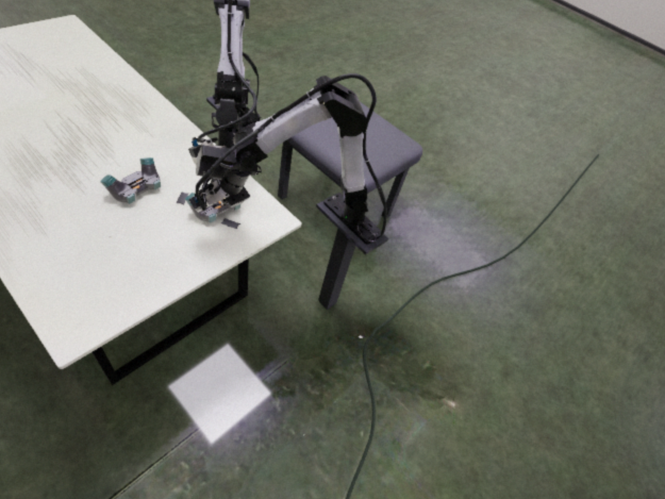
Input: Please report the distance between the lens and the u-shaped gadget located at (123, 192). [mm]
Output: 1207
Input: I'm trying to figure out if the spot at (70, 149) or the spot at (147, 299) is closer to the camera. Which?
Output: spot at (147, 299)
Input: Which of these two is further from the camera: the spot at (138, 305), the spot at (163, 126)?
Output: spot at (163, 126)
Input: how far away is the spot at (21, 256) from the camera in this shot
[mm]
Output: 1070
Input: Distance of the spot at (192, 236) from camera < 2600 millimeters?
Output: Yep
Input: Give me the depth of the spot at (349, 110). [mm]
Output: 951
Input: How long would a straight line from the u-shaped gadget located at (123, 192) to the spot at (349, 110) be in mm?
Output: 680
